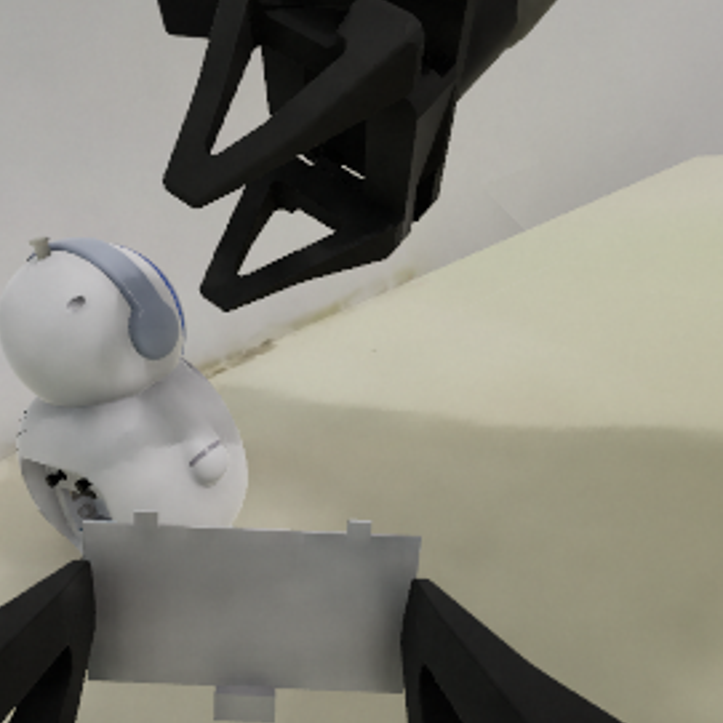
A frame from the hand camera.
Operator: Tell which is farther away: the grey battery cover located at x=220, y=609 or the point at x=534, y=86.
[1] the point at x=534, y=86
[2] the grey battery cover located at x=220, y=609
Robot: 1
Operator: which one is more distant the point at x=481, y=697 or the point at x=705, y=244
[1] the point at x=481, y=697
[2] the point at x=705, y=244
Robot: 2
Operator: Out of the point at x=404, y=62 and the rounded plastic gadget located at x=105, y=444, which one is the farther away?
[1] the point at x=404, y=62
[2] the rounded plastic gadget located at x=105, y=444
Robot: 2
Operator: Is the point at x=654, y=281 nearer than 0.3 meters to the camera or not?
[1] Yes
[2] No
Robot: 2
